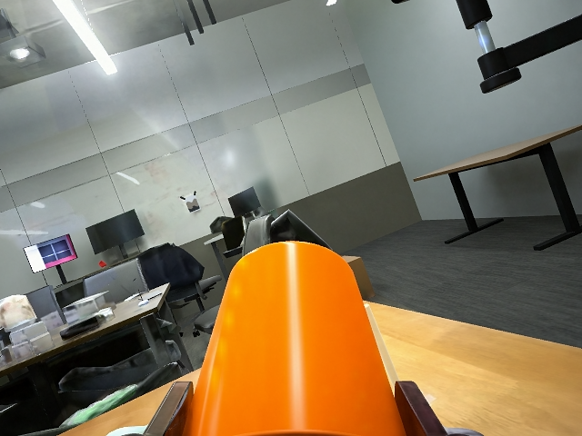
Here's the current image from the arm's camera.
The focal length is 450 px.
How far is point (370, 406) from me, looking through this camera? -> 0.130 m
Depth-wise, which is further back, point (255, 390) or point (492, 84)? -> point (492, 84)
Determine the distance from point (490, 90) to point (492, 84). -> 0.010 m
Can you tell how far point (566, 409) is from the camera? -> 0.317 m
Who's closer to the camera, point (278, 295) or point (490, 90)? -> point (278, 295)
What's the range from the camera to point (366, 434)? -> 0.121 m
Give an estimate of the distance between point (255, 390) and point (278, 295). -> 0.037 m
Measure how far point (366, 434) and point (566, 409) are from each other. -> 0.273 m
